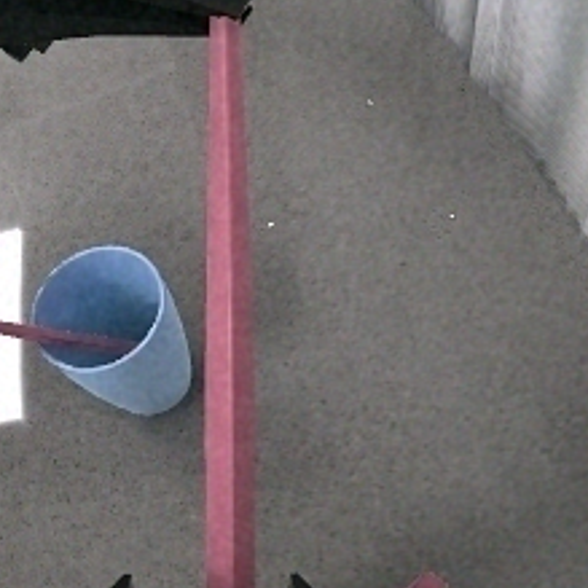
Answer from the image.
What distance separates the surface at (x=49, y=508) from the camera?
35.4 centimetres
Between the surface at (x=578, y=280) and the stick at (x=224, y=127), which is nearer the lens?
The stick at (x=224, y=127)
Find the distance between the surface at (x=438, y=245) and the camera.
42.6 centimetres
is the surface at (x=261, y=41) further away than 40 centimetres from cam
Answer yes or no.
Yes
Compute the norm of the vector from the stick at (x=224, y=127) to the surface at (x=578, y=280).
35.3 centimetres
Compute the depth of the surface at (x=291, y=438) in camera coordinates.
36.9 centimetres
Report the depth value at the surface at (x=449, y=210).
44.0 centimetres
